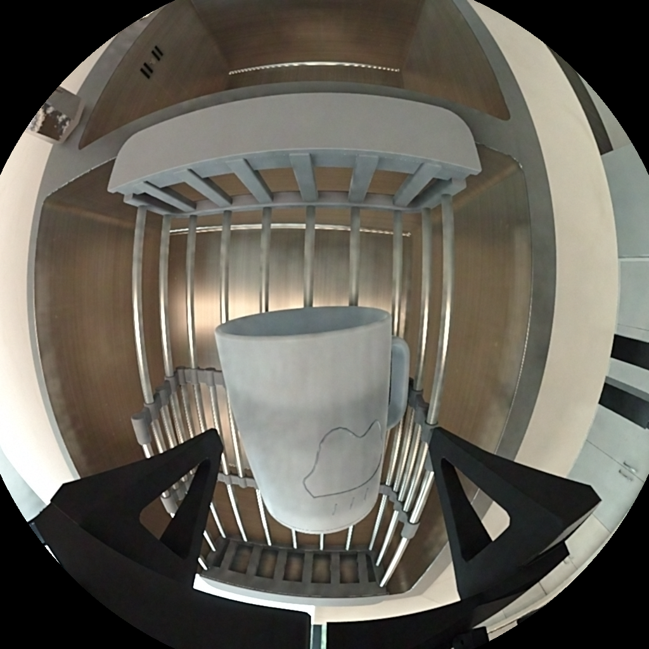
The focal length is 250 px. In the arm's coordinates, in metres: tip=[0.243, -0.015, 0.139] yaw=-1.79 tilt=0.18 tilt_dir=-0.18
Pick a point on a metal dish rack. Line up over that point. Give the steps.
Metal dish rack: pixel (366, 131)
Going straight down, the gripper lands at: (327, 390)
Error right in the image ≈ 0.020 m
Error up in the image ≈ 0.137 m
Image right, in the arm's axes = (cos(yaw), sin(yaw)) = (cos(-1.79), sin(-1.79)) = (-0.217, -0.976)
Image up, in the arm's axes = (-sin(yaw), cos(yaw)) = (0.976, -0.217)
Move = error right * image right + error up * image up = 0.020 * (-0.217, -0.976) + 0.137 * (0.976, -0.217) = (0.129, -0.049) m
Target = tip + move = (0.243, -0.015) + (0.129, -0.049) = (0.372, -0.064) m
Length of the move = sqrt(0.129^2 + (-0.049)^2) = 0.138 m
Lined up before the move (within 0.02 m)? 0.138 >= 0.02, so no
